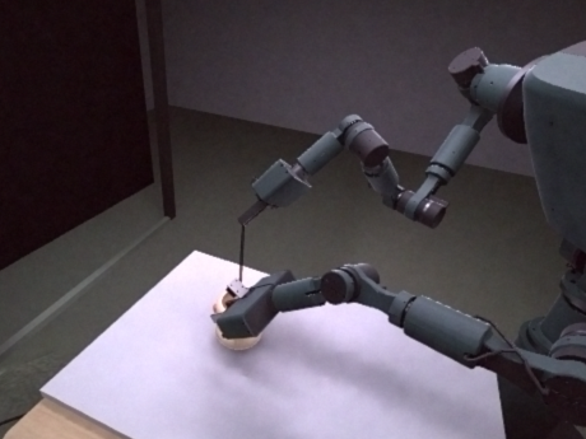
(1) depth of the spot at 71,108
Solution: 195.3cm
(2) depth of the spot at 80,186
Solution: 214.9cm
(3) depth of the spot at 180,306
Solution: 86.4cm
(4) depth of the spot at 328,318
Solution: 88.6cm
